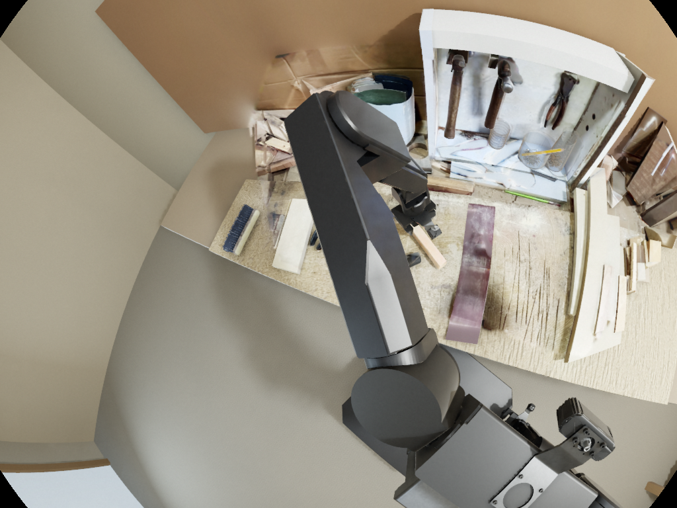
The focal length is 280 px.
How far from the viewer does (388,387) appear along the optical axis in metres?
0.289

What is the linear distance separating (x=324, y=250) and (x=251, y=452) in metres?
1.704

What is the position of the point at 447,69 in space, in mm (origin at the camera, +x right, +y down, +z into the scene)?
(316, -536, 635)

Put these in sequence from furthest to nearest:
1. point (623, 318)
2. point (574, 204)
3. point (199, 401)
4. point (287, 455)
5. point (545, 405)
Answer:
point (199, 401)
point (287, 455)
point (545, 405)
point (574, 204)
point (623, 318)

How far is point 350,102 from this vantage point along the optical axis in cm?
31.2

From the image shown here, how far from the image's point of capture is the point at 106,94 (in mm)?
1027

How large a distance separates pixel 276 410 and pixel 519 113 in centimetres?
183.1

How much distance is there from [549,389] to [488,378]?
0.532 m

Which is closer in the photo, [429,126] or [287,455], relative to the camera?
[429,126]

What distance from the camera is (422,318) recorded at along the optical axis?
1.051 feet

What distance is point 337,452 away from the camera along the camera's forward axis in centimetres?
125.9

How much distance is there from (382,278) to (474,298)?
49.3 centimetres

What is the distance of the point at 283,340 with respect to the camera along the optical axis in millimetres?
1570

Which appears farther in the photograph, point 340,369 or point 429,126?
point 340,369

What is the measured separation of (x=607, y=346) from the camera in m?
0.455

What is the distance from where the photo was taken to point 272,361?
60.73 inches

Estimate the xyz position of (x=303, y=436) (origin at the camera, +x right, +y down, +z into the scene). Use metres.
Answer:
(-0.198, 1.039, 1.336)
